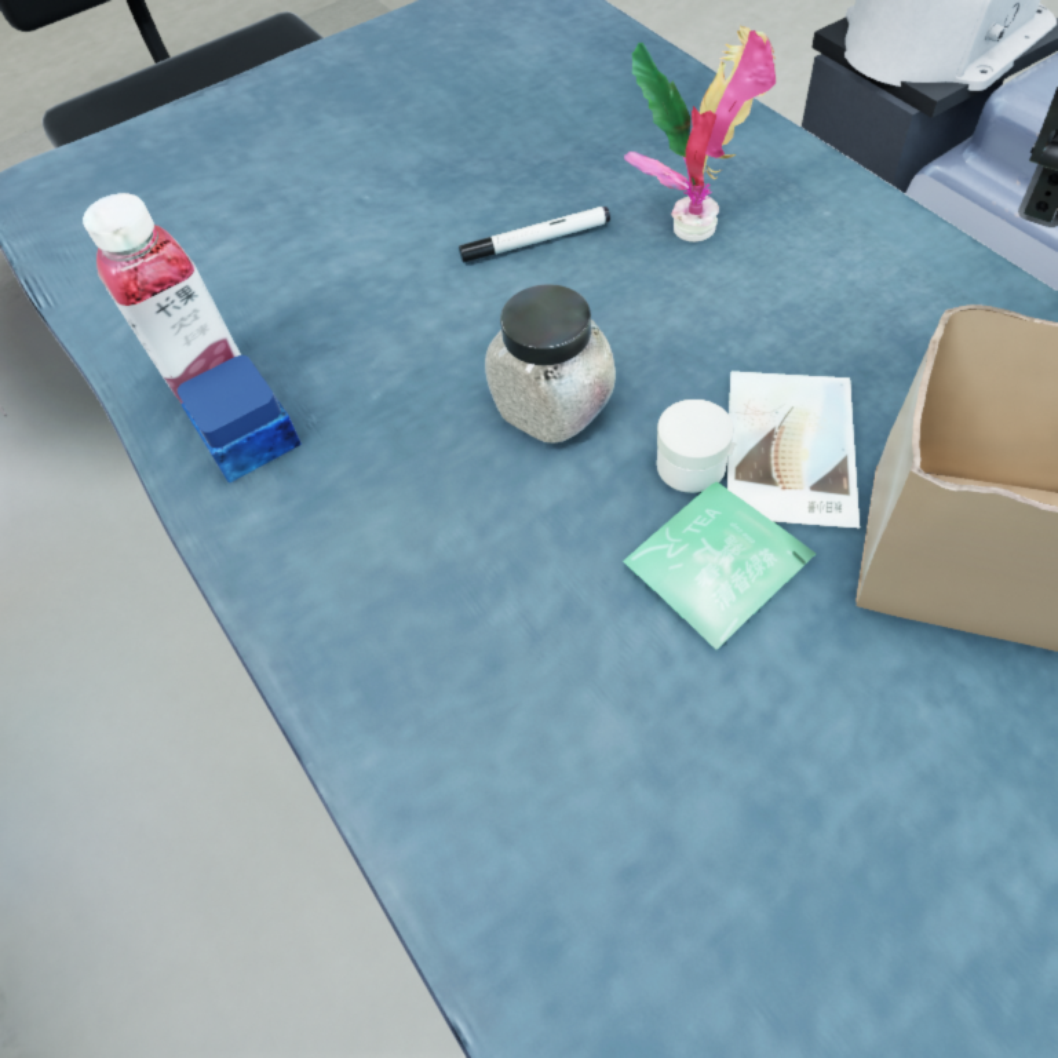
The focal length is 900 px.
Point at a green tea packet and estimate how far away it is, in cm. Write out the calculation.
Location: (692, 562)
Endpoints: (677, 513), (763, 603)
Apparent size = sqrt((763 - 677)**2 + (603 - 513)**2) = 124 px
Physical size ~ 8.9 cm
Distance from the camera = focal length * physical size / apparent size = 900 * 8.9 / 124 = 64.6 cm
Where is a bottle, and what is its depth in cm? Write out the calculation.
Location: (178, 347)
Endpoints: (132, 248), (209, 369)
Apparent size = sqrt((209 - 132)**2 + (369 - 248)**2) = 143 px
Physical size ~ 11.1 cm
Distance from the camera = focal length * physical size / apparent size = 900 * 11.1 / 143 = 69.9 cm
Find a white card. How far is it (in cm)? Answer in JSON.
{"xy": [809, 474], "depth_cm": 66.7}
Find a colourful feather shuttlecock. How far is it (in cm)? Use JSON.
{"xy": [718, 131], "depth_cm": 73.3}
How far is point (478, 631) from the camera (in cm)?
62.0
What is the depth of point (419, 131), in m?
0.947
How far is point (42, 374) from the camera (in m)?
1.863
